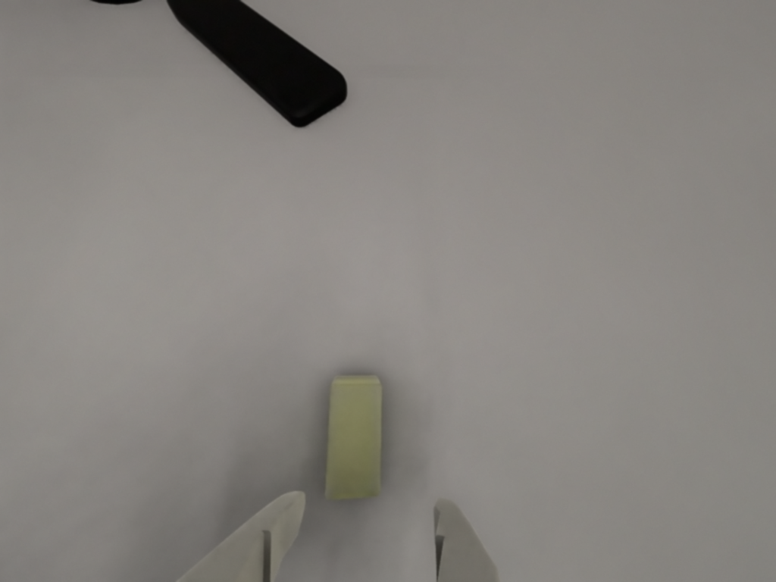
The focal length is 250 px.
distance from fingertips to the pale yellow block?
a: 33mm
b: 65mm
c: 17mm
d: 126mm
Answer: c
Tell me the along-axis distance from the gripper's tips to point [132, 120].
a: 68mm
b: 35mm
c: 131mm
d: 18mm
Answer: b
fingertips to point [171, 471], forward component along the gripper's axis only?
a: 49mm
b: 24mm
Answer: b
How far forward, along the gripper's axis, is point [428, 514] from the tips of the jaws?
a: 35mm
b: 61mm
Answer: a
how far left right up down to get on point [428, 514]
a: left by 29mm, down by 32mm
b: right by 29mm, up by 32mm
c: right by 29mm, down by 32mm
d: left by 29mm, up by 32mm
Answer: c
